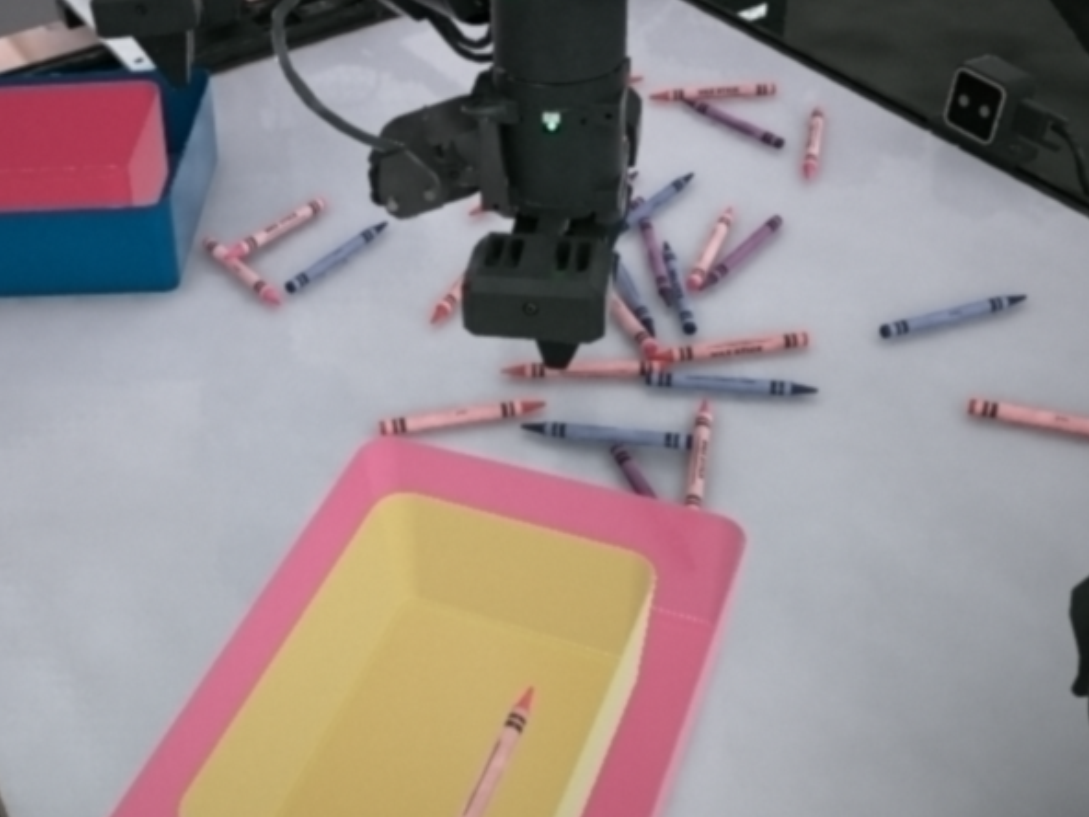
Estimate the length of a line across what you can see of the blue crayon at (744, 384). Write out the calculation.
True size ~ 9.3 cm
Opposite edges: (645, 378), (818, 390)
Apparent size = sqrt((818 - 645)**2 + (390 - 378)**2) = 173 px
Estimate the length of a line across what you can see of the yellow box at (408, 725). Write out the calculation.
True size ~ 13.5 cm
Opposite edges: (266, 668), (586, 798)
Apparent size = sqrt((586 - 266)**2 + (798 - 668)**2) = 345 px
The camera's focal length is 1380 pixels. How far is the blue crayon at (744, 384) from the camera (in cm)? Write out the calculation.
Depth = focal length * true size / apparent size = 1380 * 9.3 / 173 = 74.2 cm
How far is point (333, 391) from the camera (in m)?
0.80
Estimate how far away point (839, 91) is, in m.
1.02
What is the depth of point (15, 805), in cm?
59.5
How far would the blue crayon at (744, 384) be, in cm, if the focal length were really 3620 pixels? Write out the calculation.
Depth = focal length * true size / apparent size = 3620 * 9.3 / 173 = 194.6 cm
